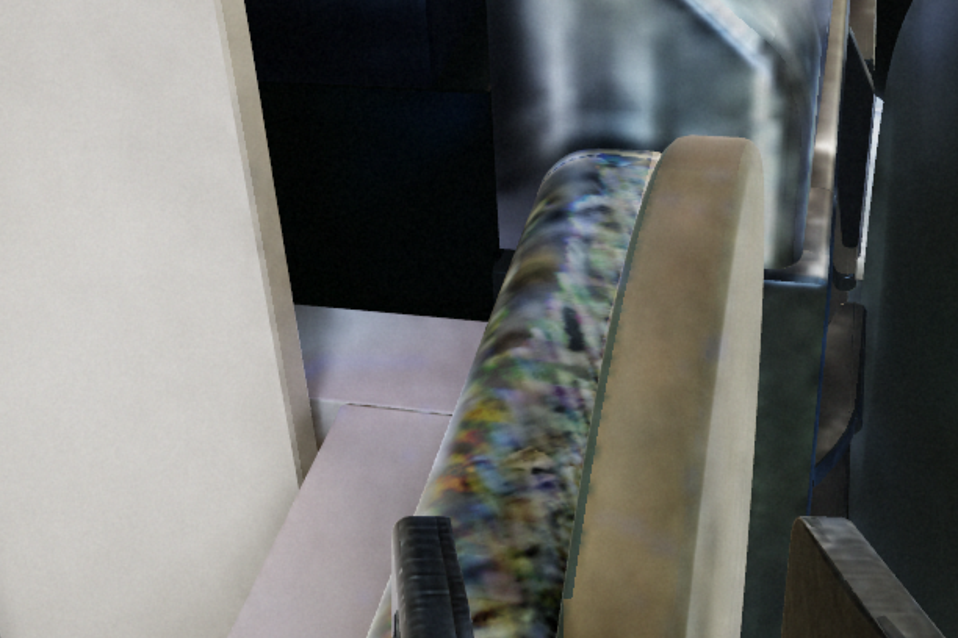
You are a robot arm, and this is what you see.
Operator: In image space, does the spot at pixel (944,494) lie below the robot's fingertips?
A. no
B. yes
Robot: A
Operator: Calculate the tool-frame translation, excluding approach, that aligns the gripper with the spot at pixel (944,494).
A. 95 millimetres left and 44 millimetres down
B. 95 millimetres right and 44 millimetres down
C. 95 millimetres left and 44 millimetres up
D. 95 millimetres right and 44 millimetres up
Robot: B
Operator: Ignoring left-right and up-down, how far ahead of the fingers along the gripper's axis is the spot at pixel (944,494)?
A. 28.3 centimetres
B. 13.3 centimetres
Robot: B
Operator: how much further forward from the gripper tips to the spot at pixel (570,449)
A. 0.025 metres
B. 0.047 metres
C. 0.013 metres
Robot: B
